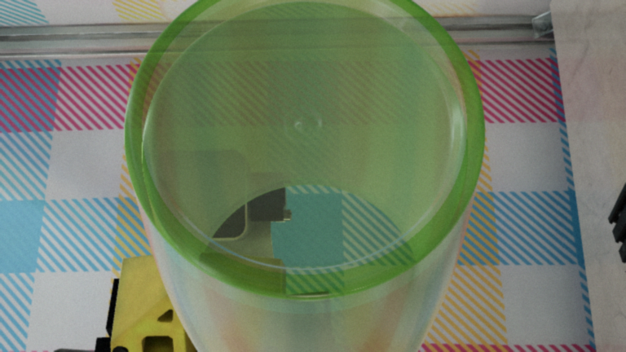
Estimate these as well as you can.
estimated depth of the spot at 566,149: 0.845 metres
camera range to the spot at 597,179: 0.694 metres
camera range to the spot at 517,209: 0.822 metres
camera-to-spot at 590,227 distance: 0.716 metres
